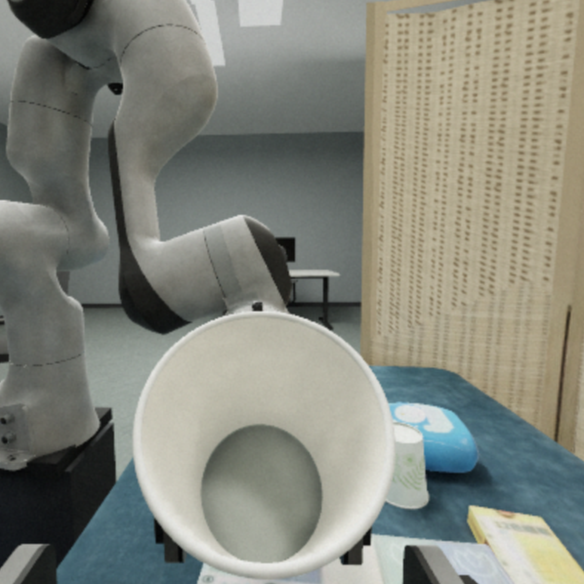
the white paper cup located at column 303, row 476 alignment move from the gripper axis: 3.0 centimeters right; 2.2 centimeters down.
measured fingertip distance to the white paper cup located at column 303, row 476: 7.1 centimeters.
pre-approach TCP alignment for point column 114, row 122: 14.5 centimeters left; 22.4 centimeters up.
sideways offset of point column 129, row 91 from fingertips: 12.4 centimeters left.
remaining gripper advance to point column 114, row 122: 30.6 centimeters.
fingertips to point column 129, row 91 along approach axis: 29.7 centimeters.
